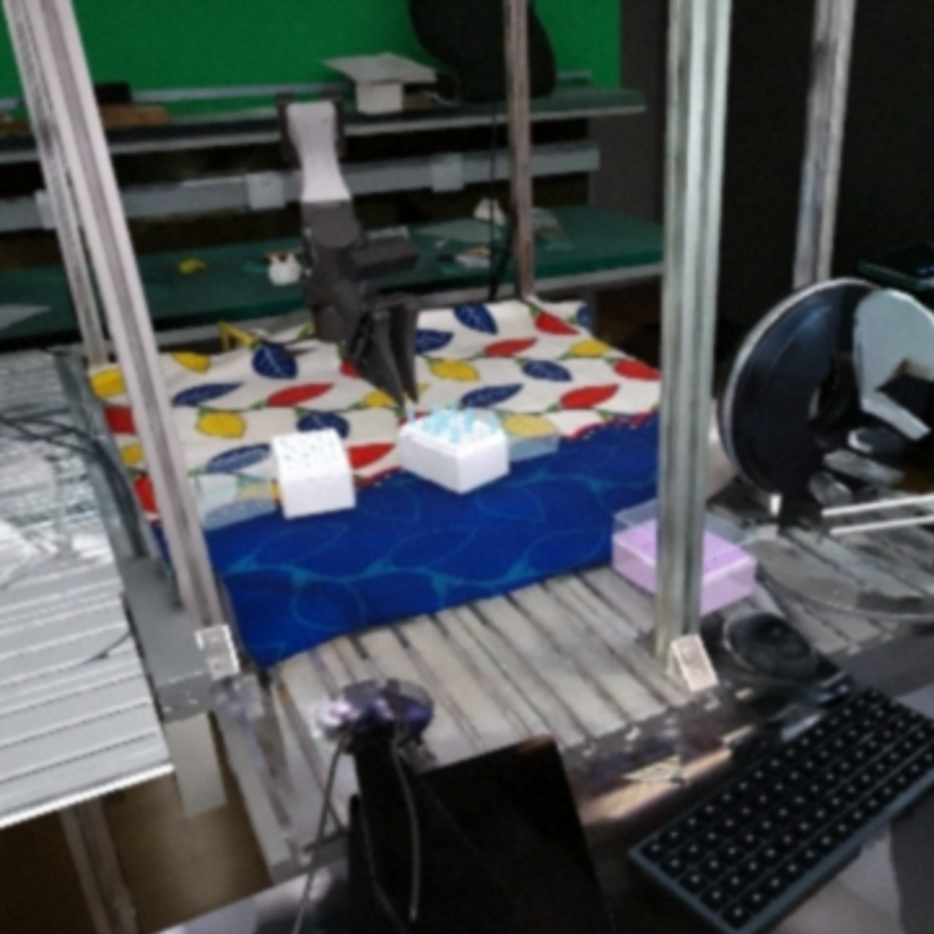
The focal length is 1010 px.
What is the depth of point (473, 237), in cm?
257.9
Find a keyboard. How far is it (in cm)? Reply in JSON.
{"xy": [751, 849], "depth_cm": 69.7}
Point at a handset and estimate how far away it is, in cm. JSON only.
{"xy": [922, 263], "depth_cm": 207.1}
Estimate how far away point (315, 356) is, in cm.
168.1
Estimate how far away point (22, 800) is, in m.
0.67
